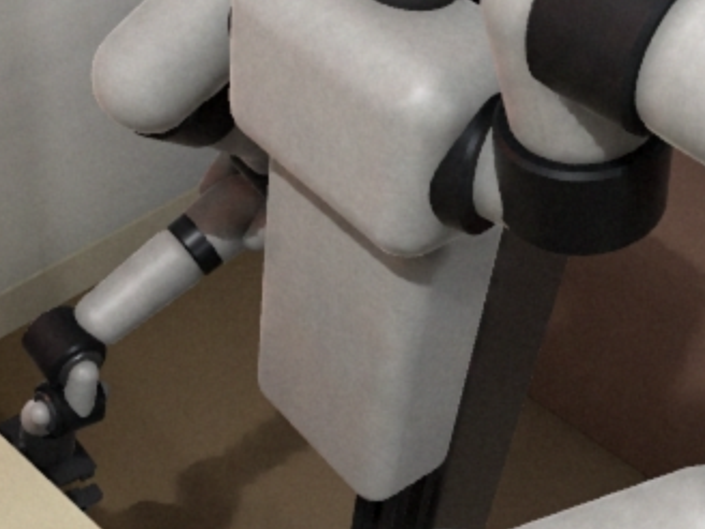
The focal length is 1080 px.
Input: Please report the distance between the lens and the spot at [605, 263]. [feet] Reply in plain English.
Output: Relative to the camera, the spot at [605, 263] sits at a depth of 5.8 ft.
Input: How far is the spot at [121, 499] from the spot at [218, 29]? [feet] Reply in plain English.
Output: The spot at [121, 499] and the spot at [218, 29] are 4.1 ft apart.
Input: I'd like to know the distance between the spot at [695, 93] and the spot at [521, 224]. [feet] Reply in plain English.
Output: From the spot at [695, 93] to the spot at [521, 224] it is 0.5 ft.
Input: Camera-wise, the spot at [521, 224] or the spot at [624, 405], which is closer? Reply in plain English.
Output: Of the spot at [521, 224] and the spot at [624, 405], the lower depth value goes to the spot at [521, 224].
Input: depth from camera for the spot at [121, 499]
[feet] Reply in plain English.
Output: The z-distance from the camera to the spot at [121, 499] is 6.0 ft.
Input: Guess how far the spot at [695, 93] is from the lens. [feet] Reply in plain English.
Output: The depth of the spot at [695, 93] is 1.5 ft.
